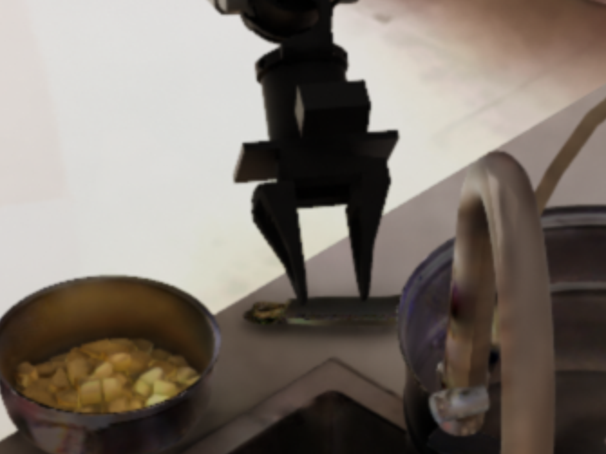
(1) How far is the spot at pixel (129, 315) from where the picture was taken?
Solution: About 1.49 meters
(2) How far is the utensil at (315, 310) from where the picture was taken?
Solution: About 1.53 meters
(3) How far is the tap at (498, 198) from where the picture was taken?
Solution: About 0.90 meters
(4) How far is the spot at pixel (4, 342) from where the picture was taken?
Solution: About 1.44 meters
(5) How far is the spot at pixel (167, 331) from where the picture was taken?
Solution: About 1.48 meters
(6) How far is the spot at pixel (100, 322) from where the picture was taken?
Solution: About 1.49 meters
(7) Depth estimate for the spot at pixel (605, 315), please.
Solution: About 1.43 meters
